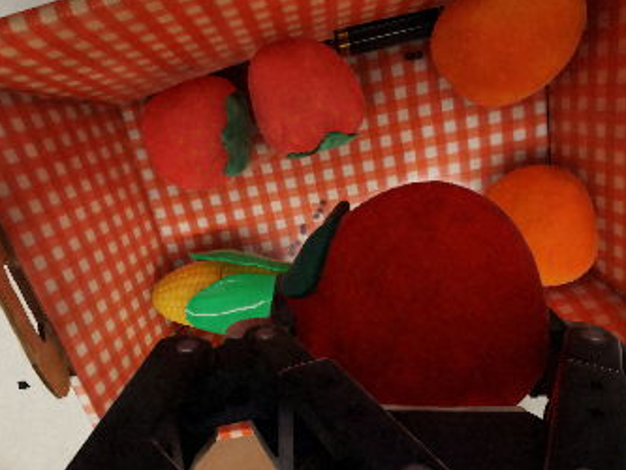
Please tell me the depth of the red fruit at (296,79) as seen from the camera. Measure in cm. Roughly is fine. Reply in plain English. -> Around 22 cm.
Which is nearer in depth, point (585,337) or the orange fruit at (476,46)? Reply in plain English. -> Point (585,337) is closer to the camera.
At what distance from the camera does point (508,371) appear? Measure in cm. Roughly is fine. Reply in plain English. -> Somewhere near 12 cm.
